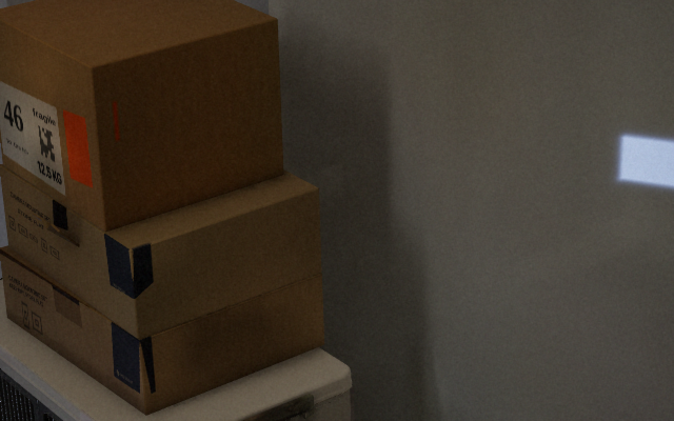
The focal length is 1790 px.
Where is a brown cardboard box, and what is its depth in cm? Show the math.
Pixel: (210, 357)
Opposite edges: (18, 325), (308, 350)
Span in pixels = √((308 − 18)² + (350 − 325)²) = 291 px
True span ≈ 35.6 cm
Distance from the camera = focal length × true span / span in pixels = 1790 × 35.6 / 291 = 219.0 cm
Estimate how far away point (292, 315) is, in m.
2.06
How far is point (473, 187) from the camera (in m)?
2.05
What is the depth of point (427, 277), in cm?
216.5
